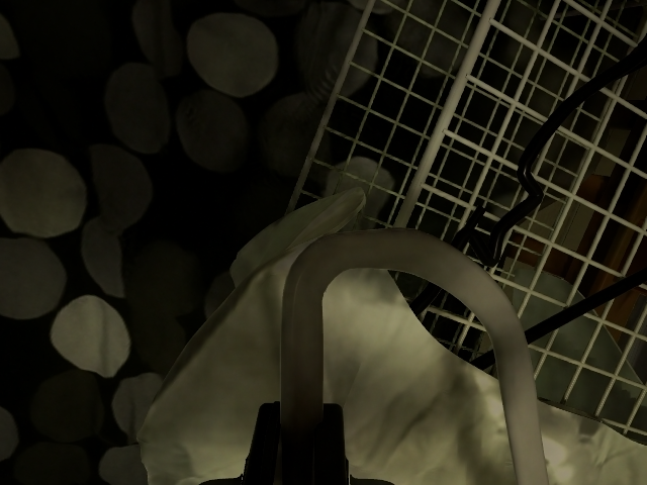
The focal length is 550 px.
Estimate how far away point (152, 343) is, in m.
0.57
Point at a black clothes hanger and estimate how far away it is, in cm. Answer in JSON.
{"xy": [528, 180], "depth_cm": 27.0}
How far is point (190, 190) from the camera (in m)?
0.56
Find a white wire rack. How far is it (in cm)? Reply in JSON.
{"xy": [362, 20], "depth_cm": 42.9}
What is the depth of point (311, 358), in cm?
12.7
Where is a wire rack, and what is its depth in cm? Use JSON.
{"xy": [477, 38], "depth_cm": 25.2}
